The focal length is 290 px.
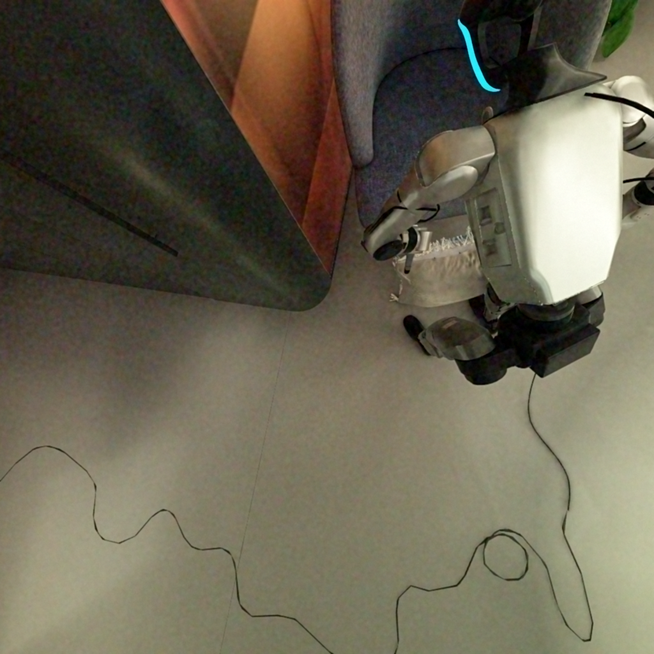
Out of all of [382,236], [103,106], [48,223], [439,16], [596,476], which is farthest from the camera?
[596,476]

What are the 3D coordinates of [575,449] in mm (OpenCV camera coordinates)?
(952, 472, 1105)

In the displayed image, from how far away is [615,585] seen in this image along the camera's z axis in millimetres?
1013

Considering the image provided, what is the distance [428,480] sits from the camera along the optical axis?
47.10 inches

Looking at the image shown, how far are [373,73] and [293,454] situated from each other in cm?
152.7

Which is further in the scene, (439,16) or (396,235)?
(439,16)

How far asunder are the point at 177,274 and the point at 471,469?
1402 mm

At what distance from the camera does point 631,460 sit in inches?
41.84

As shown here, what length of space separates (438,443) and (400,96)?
1351 mm

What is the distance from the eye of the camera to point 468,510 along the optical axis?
114.7 cm

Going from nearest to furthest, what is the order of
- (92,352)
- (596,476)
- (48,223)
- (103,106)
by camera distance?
(103,106), (48,223), (596,476), (92,352)

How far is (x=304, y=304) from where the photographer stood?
135.6cm

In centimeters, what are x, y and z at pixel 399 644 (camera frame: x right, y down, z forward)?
(28.2, 123.5, 112.1)

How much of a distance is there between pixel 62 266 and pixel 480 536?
2218 millimetres

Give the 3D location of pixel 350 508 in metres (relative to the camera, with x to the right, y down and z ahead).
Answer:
(0.103, 0.784, 1.243)

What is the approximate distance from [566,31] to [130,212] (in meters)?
1.20

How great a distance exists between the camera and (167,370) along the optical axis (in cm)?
156.1

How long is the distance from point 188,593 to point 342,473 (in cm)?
92.0

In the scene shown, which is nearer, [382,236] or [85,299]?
[382,236]

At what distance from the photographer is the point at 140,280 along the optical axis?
138.8 cm

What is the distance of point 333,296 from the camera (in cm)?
142.5

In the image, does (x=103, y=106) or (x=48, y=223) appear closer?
(x=103, y=106)

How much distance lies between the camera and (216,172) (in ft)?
1.82
